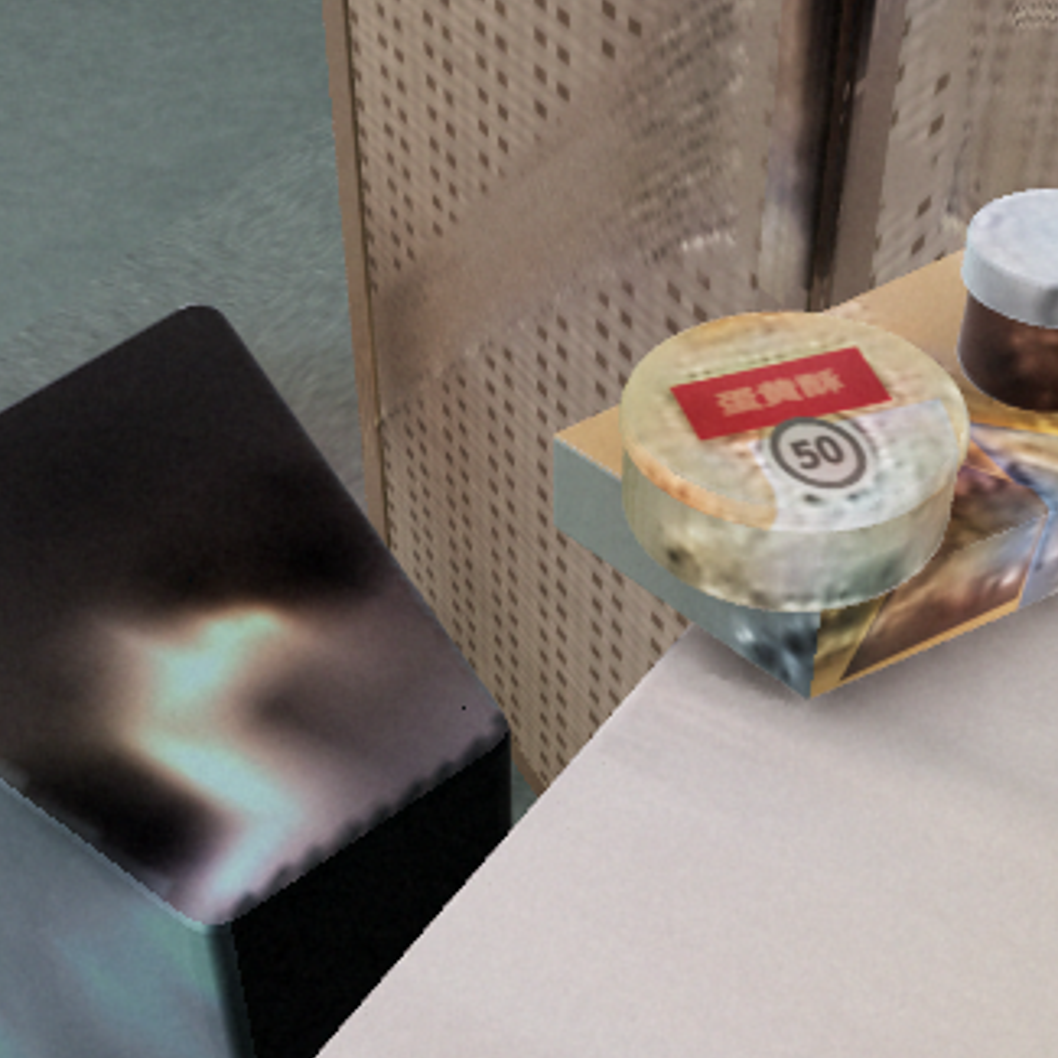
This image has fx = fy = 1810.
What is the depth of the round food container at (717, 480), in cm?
34.4
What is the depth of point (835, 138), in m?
0.681
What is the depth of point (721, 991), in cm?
32.5
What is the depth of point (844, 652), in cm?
37.2
